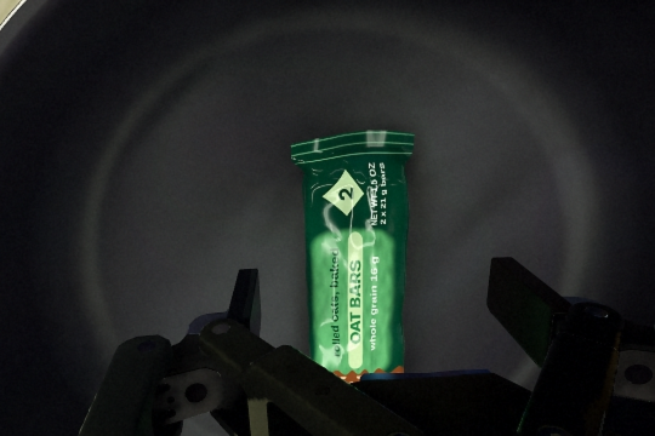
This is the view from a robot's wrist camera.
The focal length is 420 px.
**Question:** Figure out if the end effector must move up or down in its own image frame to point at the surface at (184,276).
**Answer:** Down

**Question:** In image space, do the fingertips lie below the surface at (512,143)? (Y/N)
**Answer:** Y

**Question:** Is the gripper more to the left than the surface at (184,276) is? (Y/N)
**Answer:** N

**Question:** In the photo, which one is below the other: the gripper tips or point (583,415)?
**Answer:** Point (583,415)

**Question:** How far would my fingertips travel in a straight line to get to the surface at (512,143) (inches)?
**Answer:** 3.2 in

